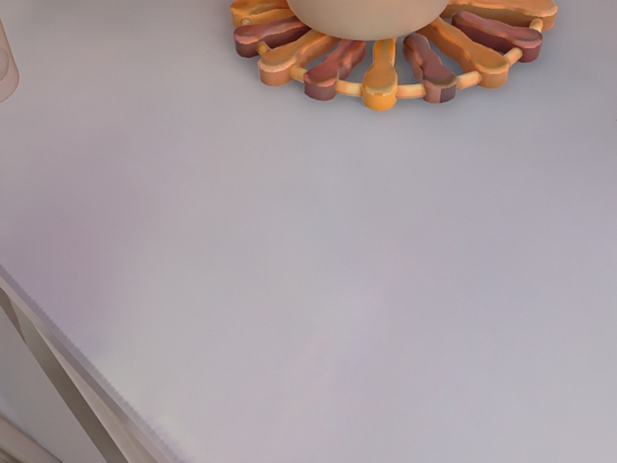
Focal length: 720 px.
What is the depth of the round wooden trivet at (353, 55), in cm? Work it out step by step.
True size ≈ 14.1 cm
Opposite edges: (239, 55), (539, 55)
Size in pixels = 539 - 239 = 300 px
Depth = focal length · true size / size in pixels = 720 · 14.1 / 300 = 33.8 cm
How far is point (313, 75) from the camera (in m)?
0.33
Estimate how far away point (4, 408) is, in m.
0.28
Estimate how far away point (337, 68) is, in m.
0.33
